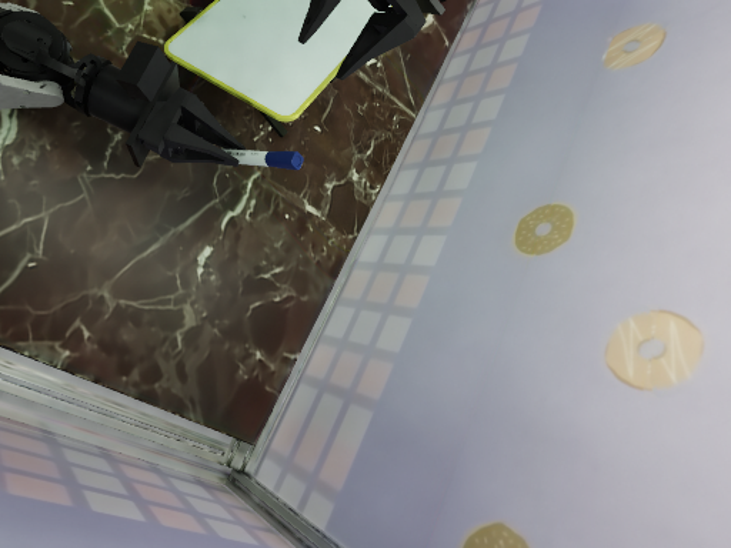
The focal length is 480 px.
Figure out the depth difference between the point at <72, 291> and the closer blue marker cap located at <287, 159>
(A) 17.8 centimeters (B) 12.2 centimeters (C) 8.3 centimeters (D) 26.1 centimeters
B
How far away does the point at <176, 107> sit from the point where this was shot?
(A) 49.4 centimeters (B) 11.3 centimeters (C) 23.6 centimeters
A
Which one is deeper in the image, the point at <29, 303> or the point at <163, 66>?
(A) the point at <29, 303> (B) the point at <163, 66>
A
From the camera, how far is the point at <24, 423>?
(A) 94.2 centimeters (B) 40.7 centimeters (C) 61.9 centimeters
C
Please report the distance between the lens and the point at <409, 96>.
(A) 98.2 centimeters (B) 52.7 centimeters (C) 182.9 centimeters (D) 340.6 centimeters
A
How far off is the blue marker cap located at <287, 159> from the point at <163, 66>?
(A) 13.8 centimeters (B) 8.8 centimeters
A
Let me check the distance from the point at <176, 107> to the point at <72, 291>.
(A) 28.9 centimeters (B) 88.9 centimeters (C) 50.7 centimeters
A
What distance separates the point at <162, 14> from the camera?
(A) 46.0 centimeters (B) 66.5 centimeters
B
